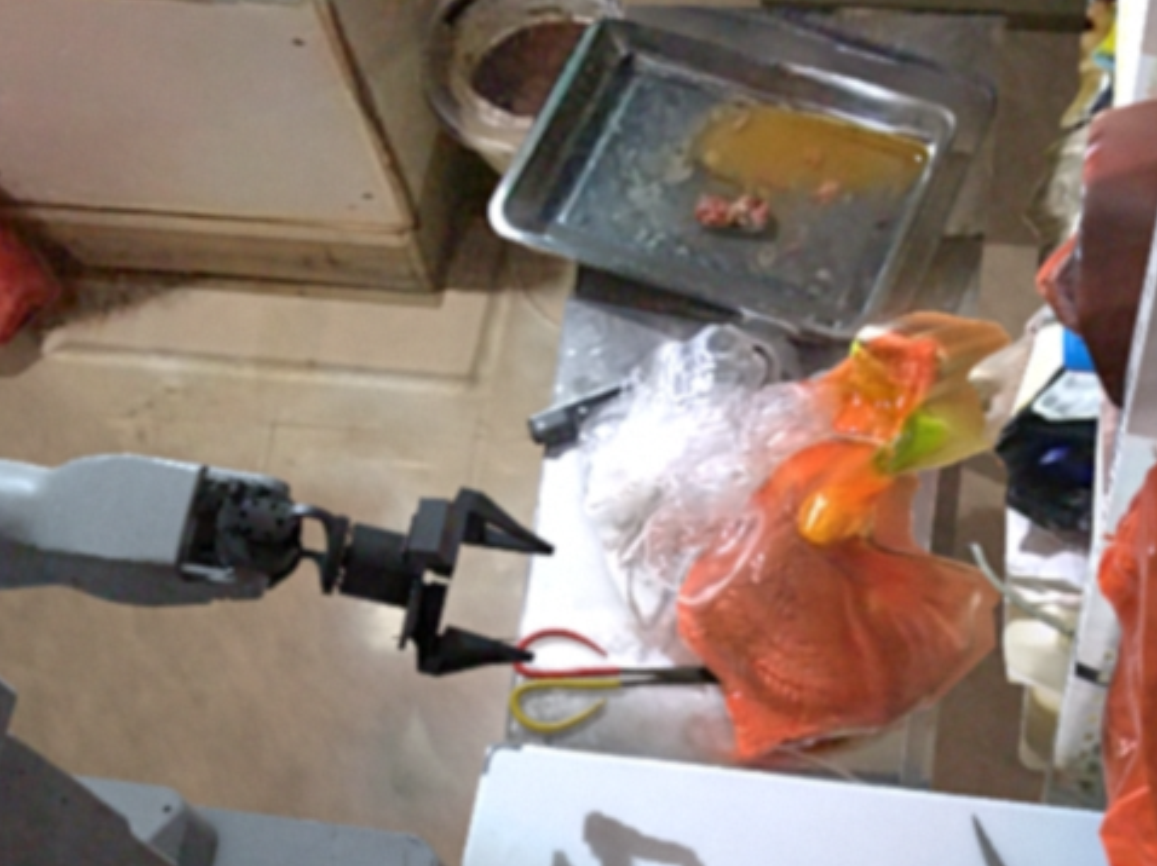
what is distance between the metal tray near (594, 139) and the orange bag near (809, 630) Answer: ~0.65 m
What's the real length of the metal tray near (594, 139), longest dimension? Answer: ~0.41 m
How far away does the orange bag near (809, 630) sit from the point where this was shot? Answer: ~1.52 m
